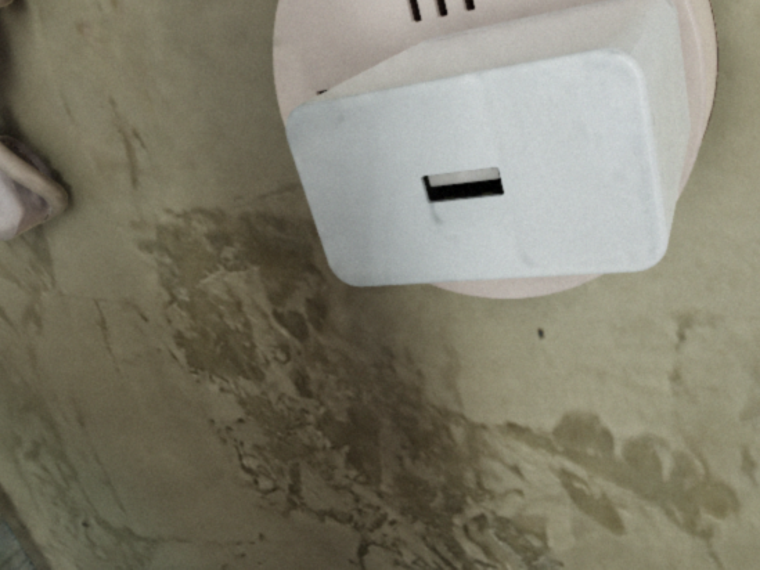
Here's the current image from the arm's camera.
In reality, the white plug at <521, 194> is 64 mm wide.
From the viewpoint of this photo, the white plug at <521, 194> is 99 mm away.
